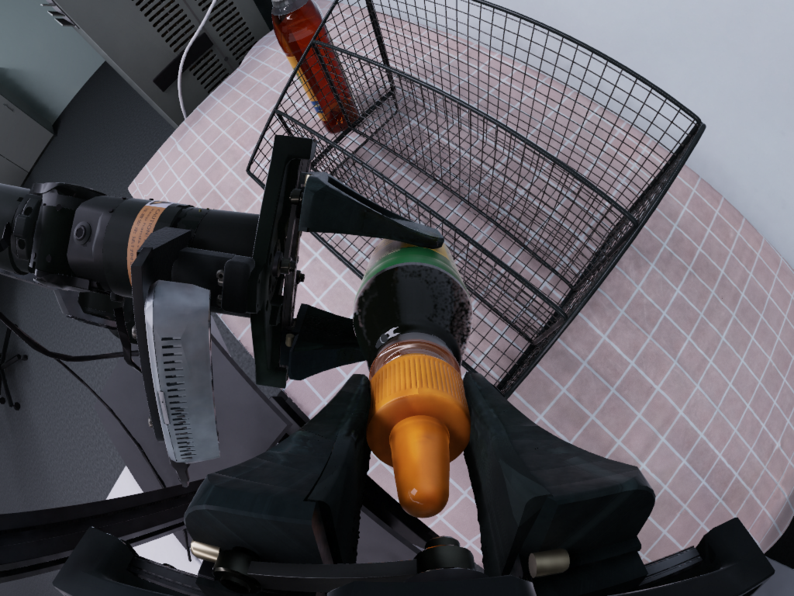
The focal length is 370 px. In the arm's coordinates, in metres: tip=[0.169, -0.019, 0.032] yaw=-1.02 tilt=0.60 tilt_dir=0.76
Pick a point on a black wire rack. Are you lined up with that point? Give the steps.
Black wire rack: pixel (554, 326)
Spot straight below the gripper: (418, 397)
Error right in the image ≈ 0.090 m
Error up in the image ≈ 0.048 m
Image right, in the arm's axes = (cos(yaw), sin(yaw)) = (cos(-1.02), sin(-1.02)) = (0.523, -0.852)
Image up, in the arm's axes = (-sin(yaw), cos(yaw)) = (0.852, 0.523)
Move = error right × image right + error up × image up = 0.090 × (0.523, -0.852) + 0.048 × (0.852, 0.523) = (0.088, -0.052) m
New position = tip + move = (0.169, -0.019) + (0.088, -0.052) = (0.257, -0.071) m
Distance to move = √(0.088² + (-0.052)²) = 0.102 m
Lined up (within 0.02 m)? 0.102 ≥ 0.02, so no
